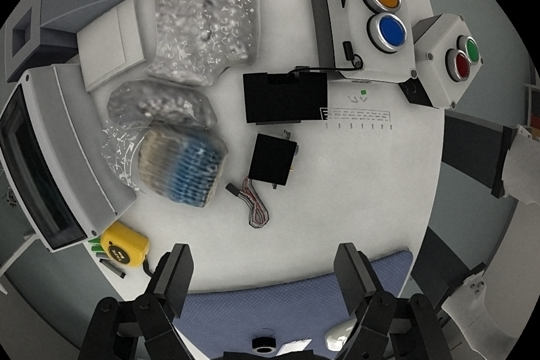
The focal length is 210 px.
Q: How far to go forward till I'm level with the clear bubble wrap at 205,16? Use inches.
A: 3.4
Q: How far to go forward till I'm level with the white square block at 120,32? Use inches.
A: 4.0
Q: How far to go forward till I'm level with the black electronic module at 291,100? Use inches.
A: 3.3
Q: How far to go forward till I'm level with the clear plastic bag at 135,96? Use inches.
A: 3.6
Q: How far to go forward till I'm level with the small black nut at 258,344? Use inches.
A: 2.3
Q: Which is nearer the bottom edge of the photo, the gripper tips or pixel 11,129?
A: the gripper tips
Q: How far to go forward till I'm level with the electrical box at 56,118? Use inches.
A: 1.7
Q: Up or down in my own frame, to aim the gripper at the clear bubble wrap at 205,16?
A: up
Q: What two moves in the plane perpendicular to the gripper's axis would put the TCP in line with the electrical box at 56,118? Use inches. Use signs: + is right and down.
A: [-7.4, -3.5]
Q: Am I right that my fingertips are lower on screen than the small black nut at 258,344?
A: no
